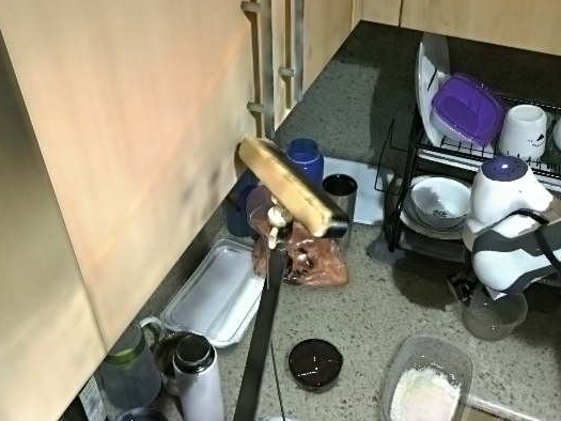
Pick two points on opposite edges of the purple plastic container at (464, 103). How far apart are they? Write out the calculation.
True size ≈ 14.9 cm
Edges: (442, 86), (498, 129)
Size in the image = √((498 - 442)² + (129 - 86)²) = 71 px
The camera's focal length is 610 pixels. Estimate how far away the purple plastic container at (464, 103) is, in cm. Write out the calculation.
Distance from the camera = focal length · true size / size in the image = 610 · 14.9 / 71 = 128.0 cm
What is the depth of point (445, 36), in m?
1.349
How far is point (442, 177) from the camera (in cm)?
148.5
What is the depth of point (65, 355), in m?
0.512
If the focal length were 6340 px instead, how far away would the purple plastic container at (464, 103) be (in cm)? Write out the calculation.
Distance from the camera = focal length · true size / size in the image = 6340 · 14.9 / 71 = 1330.5 cm
